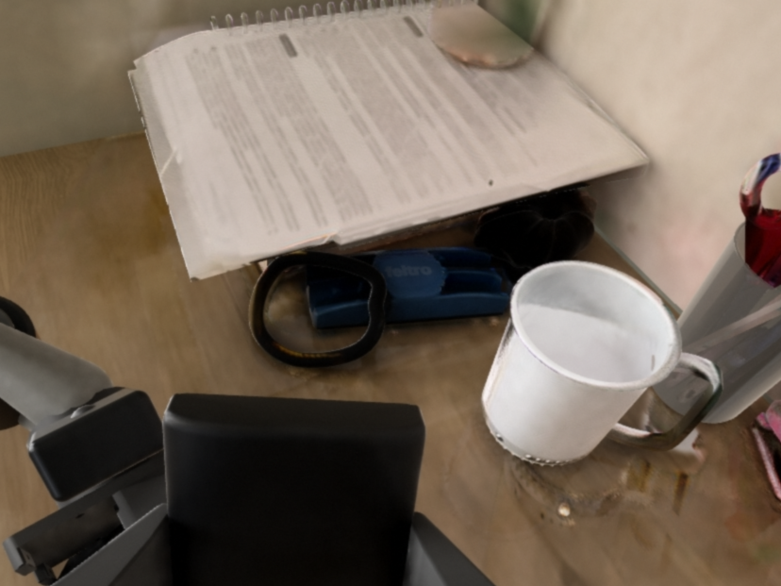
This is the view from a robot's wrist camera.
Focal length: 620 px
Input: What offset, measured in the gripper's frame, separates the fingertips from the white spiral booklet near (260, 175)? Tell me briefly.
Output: Looks like 1 inch left, 0 inches up and 12 inches forward.
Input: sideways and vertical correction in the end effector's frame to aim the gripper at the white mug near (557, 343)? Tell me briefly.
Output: Go 6 inches right and 3 inches down.
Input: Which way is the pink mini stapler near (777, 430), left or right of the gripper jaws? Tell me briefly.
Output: Right for the pink mini stapler near (777, 430).
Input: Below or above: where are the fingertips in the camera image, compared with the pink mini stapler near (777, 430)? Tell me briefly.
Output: In the camera image, the fingertips are below the pink mini stapler near (777, 430).
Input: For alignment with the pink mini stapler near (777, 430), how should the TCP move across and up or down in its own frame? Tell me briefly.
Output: Shift 11 inches right and 5 inches down.
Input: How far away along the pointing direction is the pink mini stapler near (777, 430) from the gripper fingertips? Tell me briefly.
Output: 9 inches more.
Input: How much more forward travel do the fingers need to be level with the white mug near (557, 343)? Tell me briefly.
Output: Looks like 10 inches.
